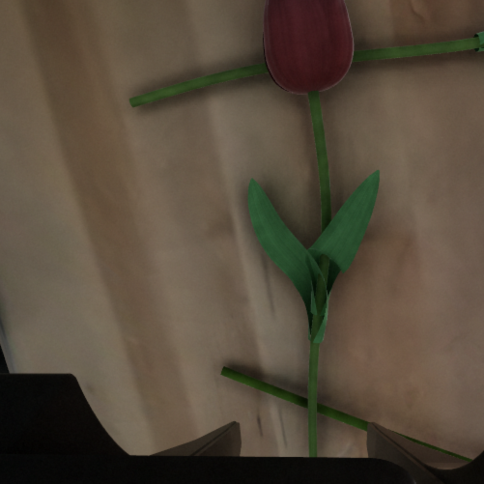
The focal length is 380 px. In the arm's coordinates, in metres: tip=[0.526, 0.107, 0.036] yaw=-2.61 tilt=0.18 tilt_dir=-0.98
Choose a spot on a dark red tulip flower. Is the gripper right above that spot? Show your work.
Dark red tulip flower: at (316, 59)
Where the gripper would land: (303, 343)
Offset right in the picture ≈ 0.006 m
Offset up in the picture ≈ 0.137 m
Picture right, in the arm's axes = (cos(yaw), sin(yaw)) = (cos(-2.61), sin(-2.61)) = (-0.862, -0.507)
Picture up, in the arm's axes = (-sin(yaw), cos(yaw)) = (0.507, -0.862)
Move = offset right · picture right + offset up · picture up = 0.006 · (-0.862, -0.507) + 0.137 · (0.507, -0.862) = (0.064, -0.121) m
Goal = tip + move = (0.526, 0.107) + (0.064, -0.121) = (0.590, -0.014) m
Distance to move = √(0.064² + (-0.121)²) = 0.137 m
Lined up (within 0.02 m)? 0.137 ≥ 0.02, so no
